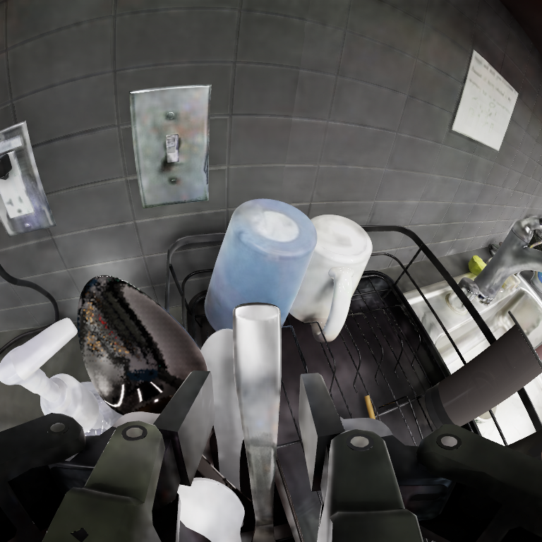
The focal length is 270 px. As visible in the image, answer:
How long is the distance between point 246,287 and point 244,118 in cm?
14.6

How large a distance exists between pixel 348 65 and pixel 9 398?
546 mm

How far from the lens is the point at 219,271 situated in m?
0.219

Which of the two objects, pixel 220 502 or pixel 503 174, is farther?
pixel 503 174

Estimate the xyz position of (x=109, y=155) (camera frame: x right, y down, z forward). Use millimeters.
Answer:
(-139, -100, 184)

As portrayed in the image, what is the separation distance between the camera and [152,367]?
11.6 centimetres

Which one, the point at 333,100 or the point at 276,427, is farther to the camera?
the point at 333,100

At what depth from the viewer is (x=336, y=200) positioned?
306 mm

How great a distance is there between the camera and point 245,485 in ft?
0.514

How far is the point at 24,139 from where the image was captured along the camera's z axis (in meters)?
0.134

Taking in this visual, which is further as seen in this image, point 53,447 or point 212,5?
point 212,5

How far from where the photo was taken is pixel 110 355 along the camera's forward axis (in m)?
0.105

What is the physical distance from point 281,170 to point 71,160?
20.2 cm

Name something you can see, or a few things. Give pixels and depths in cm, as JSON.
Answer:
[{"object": "steel table knife", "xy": [256, 357], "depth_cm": 9.6}, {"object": "black dish rack", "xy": [425, 249], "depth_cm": 30.0}, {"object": "grey flanged cylinder", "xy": [442, 404], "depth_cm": 18.9}, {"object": "black cable", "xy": [5, 274], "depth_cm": 13.7}]

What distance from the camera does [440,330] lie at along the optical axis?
0.357 metres

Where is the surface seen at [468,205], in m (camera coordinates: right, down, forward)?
(0.386, -0.129, 0.408)

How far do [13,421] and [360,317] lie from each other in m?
0.489

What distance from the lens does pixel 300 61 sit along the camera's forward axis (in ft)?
0.587
